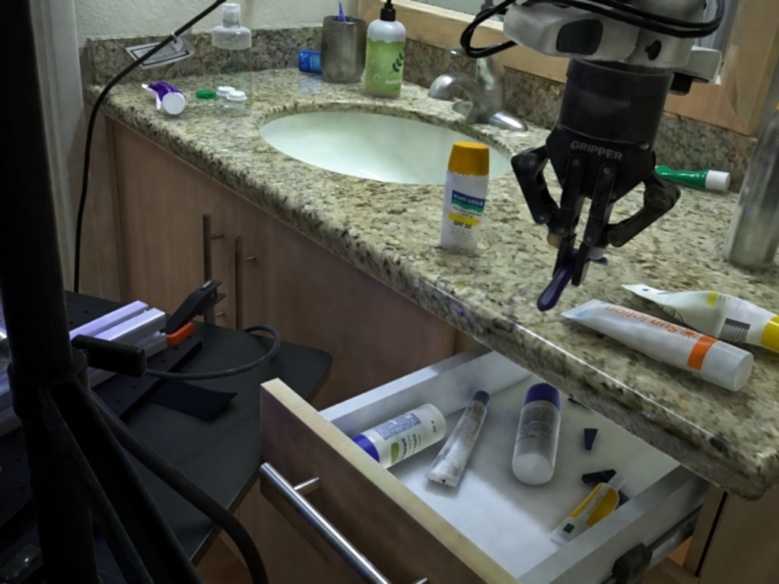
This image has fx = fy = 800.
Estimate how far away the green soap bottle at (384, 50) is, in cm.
133.7
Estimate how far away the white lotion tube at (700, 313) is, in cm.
74.0
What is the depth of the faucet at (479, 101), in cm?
124.2
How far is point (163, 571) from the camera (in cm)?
34.9
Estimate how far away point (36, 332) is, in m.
0.41
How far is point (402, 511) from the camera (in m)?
0.55
